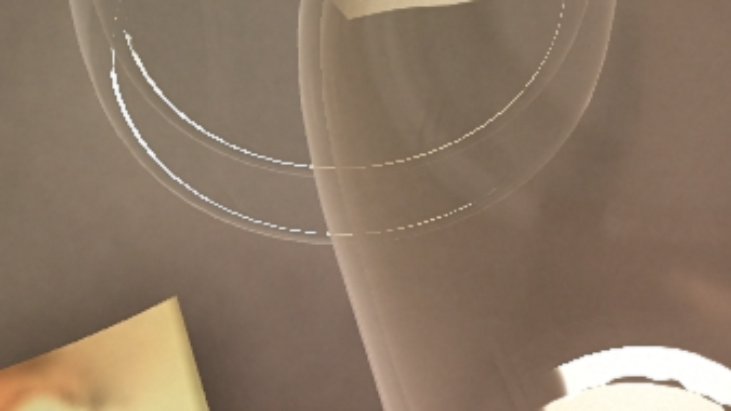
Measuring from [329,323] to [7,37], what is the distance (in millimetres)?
71

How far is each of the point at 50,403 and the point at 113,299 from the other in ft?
0.12

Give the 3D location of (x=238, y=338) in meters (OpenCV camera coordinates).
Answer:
(-0.018, 0.019, 0.633)

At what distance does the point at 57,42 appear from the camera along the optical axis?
66.3cm

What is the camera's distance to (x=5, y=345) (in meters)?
0.63

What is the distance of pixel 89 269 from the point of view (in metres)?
0.64

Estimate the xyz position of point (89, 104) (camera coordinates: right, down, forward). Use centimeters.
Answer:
(-4.1, -1.5, 65.7)

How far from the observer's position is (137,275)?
64.0 cm

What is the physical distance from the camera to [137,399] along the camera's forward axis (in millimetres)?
601

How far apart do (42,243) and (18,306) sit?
0.01 meters

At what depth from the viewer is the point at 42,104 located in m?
0.66

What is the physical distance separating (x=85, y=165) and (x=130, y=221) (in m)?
0.01

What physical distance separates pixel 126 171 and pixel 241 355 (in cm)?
3.7

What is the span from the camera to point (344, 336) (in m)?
0.63

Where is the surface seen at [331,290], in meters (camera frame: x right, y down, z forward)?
(-0.005, 0.012, 0.637)

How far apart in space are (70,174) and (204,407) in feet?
0.22

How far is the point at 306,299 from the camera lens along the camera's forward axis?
0.64 metres

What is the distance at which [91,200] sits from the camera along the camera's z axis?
0.65 meters
